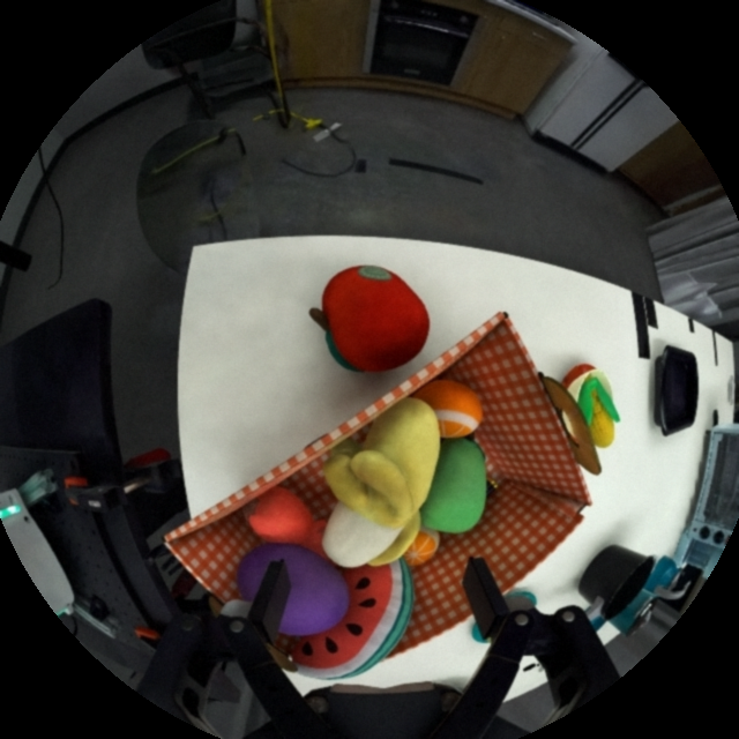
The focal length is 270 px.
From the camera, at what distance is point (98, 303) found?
0.17 metres

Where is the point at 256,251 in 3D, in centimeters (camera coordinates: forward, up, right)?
(23.0, 11.3, -10.8)

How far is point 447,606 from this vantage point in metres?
0.15

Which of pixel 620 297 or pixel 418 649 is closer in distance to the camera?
pixel 418 649

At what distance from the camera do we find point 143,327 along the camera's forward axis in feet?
3.00

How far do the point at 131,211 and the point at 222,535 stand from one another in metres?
1.73

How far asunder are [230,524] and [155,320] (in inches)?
45.52

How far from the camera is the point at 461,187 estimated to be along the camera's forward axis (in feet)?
3.57

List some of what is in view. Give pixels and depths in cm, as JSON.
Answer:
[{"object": "red plush toy", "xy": [377, 303], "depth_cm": 15.6}, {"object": "black tray", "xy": [676, 367], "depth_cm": 29.3}, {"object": "banana plush toy", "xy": [397, 468], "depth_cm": 13.7}, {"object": "black saucepan", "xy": [613, 557], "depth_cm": 22.2}, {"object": "strawberry plush toy", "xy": [278, 524], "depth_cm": 16.0}]

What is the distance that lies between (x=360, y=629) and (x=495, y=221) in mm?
1454

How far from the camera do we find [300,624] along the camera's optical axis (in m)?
0.11

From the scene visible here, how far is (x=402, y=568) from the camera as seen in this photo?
16.8cm

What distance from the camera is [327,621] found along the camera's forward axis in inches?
4.71

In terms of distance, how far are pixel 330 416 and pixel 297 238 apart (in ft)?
0.55

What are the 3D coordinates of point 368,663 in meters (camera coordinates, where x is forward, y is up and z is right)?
(0.109, -0.200, 0.000)

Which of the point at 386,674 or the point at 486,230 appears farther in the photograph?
the point at 486,230

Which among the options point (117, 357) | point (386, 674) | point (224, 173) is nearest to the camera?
point (386, 674)

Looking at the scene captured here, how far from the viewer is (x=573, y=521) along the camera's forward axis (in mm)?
150
